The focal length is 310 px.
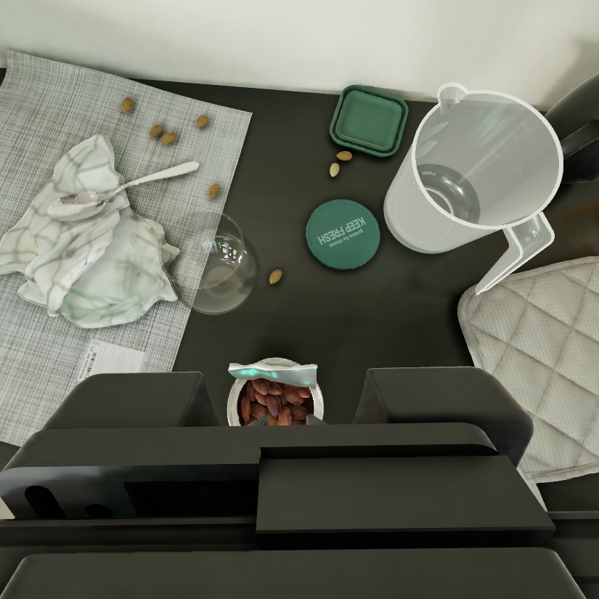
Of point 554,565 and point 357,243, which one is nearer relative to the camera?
point 554,565

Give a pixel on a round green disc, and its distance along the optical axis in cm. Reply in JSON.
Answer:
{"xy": [347, 248], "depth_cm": 37.1}

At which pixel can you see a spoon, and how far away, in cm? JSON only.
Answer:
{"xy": [78, 203], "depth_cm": 34.3}

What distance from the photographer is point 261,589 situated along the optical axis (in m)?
0.03

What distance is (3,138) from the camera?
362mm

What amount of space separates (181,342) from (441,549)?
0.35m

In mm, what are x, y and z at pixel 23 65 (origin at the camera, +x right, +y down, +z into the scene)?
(-357, -303, 372)

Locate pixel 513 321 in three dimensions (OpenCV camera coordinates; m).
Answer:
(0.233, 0.022, 0.361)

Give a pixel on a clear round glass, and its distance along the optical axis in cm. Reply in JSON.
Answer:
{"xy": [194, 254], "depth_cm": 34.1}

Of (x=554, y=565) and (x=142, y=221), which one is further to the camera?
(x=142, y=221)

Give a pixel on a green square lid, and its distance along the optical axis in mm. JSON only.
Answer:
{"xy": [367, 112], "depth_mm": 406}

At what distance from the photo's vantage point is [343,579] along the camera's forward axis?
0.091 feet

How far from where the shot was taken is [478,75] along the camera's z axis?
39.3cm

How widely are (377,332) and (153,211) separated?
300mm

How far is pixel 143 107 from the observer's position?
15.16 inches

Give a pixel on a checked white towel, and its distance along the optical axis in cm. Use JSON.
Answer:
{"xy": [116, 277], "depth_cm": 34.5}

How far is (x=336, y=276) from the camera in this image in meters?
0.37

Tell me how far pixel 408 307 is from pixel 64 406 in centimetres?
36.6

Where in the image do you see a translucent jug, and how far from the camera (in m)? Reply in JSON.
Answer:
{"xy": [494, 138], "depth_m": 0.323}

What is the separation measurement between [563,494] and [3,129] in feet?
2.52

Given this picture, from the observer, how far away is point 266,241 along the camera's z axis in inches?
14.64

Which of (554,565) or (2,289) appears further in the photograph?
(2,289)

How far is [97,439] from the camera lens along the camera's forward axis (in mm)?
38
